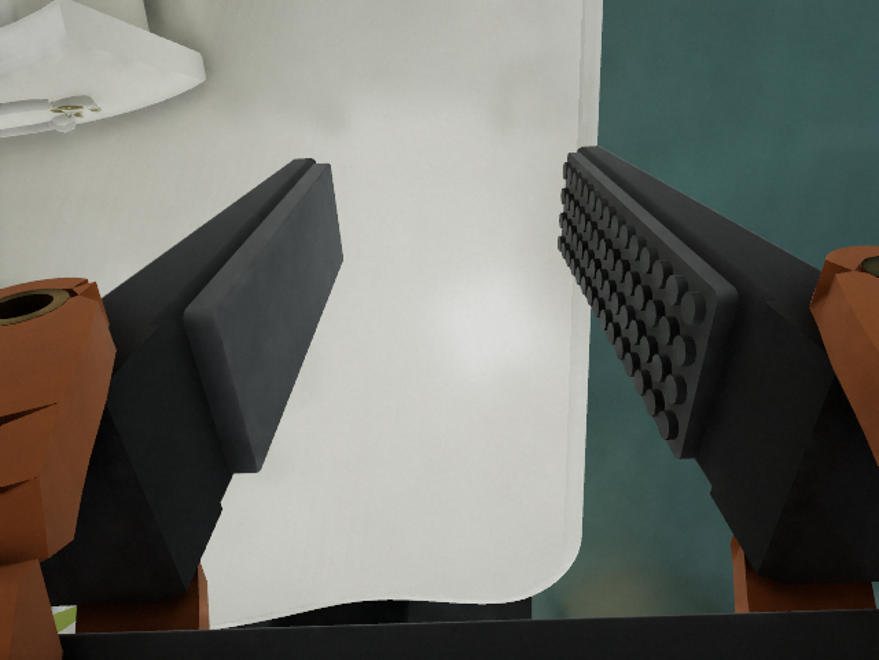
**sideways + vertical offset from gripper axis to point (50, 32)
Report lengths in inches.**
left by 3.1; up by 1.2

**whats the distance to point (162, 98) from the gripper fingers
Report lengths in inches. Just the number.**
4.6

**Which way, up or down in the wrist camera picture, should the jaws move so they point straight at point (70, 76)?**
up

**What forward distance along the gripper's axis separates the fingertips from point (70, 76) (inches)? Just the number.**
1.1

